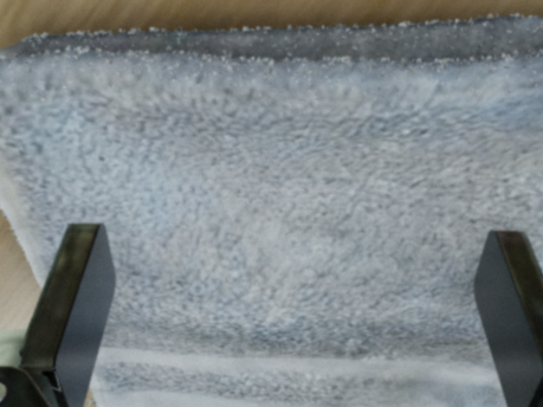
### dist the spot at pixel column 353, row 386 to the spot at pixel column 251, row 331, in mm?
approx. 53 millimeters

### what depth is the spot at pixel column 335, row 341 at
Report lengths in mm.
approx. 231 millimeters

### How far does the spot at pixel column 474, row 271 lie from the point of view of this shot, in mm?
approx. 204 millimeters

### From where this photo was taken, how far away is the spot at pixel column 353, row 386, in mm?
approx. 248 millimeters

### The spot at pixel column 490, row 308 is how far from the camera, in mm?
approx. 142 millimeters

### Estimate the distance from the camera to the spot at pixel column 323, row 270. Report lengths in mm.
approx. 206 millimeters

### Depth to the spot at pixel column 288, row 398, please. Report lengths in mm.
approx. 253 millimeters

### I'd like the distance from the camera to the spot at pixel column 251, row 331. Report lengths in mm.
approx. 222 millimeters

